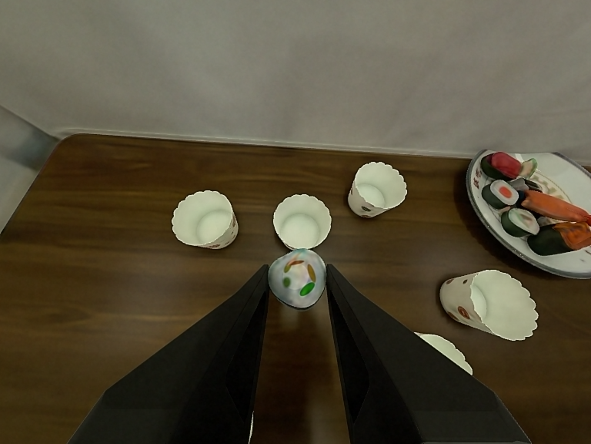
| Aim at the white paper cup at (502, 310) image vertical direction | Down |
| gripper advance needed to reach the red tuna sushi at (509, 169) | 0.160 meters |
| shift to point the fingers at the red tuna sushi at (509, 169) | Right by 0.279 meters, up by 0.026 meters |
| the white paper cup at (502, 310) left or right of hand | Right |
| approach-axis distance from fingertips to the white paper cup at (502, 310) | 0.041 meters |
